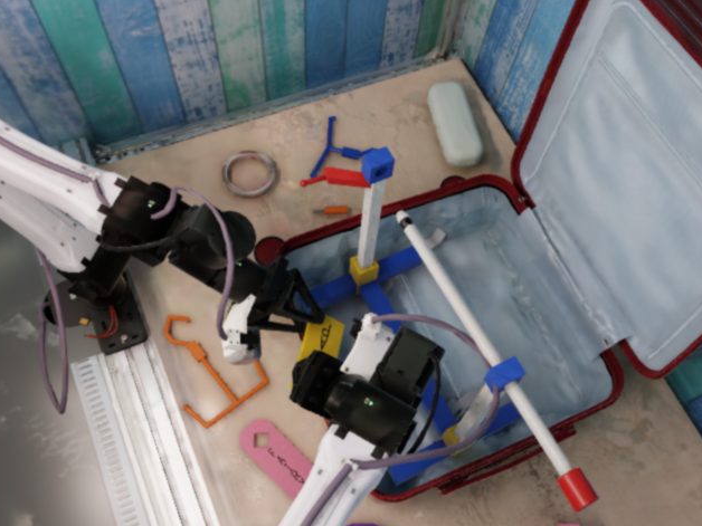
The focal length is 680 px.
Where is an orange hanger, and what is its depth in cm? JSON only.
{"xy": [198, 356], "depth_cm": 105.5}
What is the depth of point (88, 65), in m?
1.087
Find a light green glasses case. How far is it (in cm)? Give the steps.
Pixel: (455, 103)
Opposite edges: (436, 130), (472, 118)
Span in the image = √((472 - 436)² + (130 - 118)²) = 38 px
Real span ≈ 7.2 cm
Distance = focal length × real span / span in the image = 680 × 7.2 / 38 = 128.8 cm
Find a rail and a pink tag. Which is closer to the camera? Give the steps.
Rail: pixel (575, 479), depth ≈ 66.0 cm
Pink tag: pixel (271, 458), depth ≈ 100.4 cm
Depths: 66.0 < 100.4
Closer: rail
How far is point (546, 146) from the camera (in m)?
1.071
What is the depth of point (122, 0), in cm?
101.1
